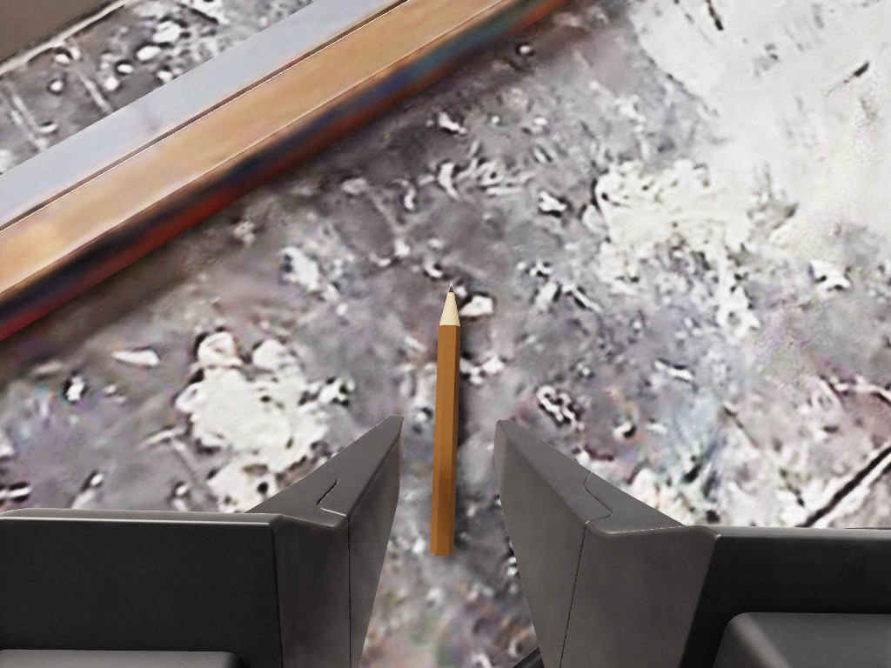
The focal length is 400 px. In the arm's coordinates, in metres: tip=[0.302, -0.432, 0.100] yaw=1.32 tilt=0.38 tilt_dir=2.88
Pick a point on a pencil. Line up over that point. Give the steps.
Pencil: at (452, 345)
Going straight down, the gripper lands at: (446, 430)
Offset right in the picture ≈ 0.001 m
Offset up in the picture ≈ 0.027 m
Picture right, in the arm's axes = (cos(yaw), sin(yaw)) = (cos(1.32), sin(1.32)) = (0.248, 0.969)
Picture up, in the arm's axes = (-sin(yaw), cos(yaw)) = (-0.969, 0.248)
Move = offset right × picture right + offset up × picture up = 0.001 × (0.248, 0.969) + 0.027 × (-0.969, 0.248) = (-0.026, 0.008) m
New position = tip + move = (0.302, -0.432) + (-0.026, 0.008) = (0.276, -0.424) m
Length of the move = √((-0.026)² + 0.008²) = 0.027 m
Lined up before moving (within 0.02 m)? 0.027 ≥ 0.02, so no
